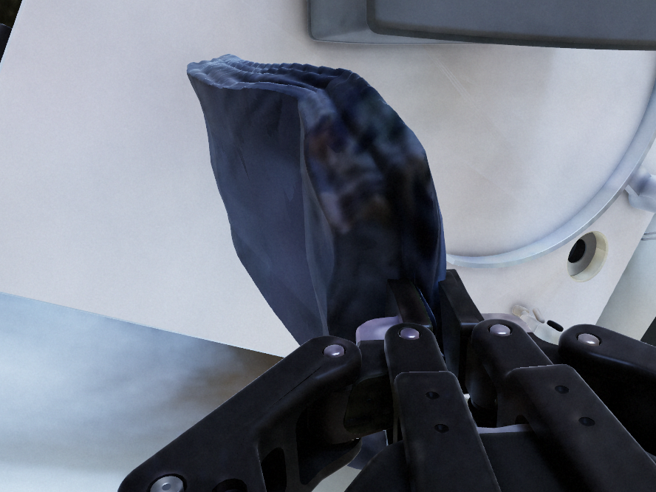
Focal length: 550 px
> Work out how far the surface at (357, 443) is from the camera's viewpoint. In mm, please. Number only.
128
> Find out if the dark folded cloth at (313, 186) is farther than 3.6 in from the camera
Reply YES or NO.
YES
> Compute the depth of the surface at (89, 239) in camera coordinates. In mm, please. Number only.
452
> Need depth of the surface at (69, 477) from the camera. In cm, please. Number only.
56.3
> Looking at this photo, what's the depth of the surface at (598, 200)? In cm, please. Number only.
65.1
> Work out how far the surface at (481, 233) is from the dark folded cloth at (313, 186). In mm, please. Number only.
473
